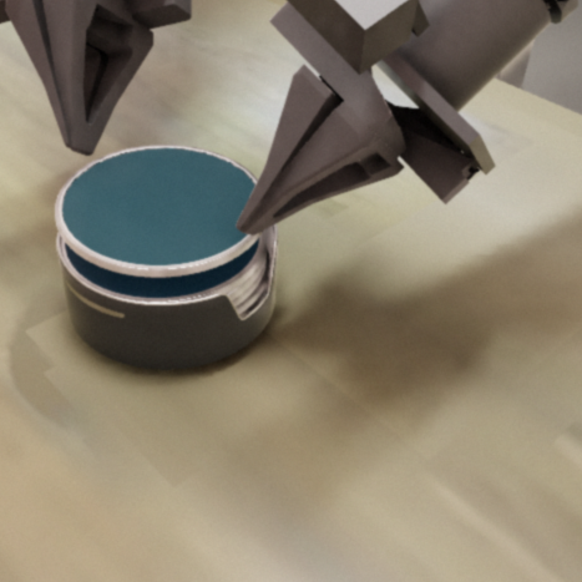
Q1. From where the camera is, is the surface at [279, 0] the more distant one compared to the surface at [35, 405]?
A1. Yep.

Q2. In this image, is the dark teal coaster at [107, 226] over 24 inches away from the camera?
A2. Nope.

Q3. Camera-to-black coaster holder at [221, 323] range?
A3. 15 inches.

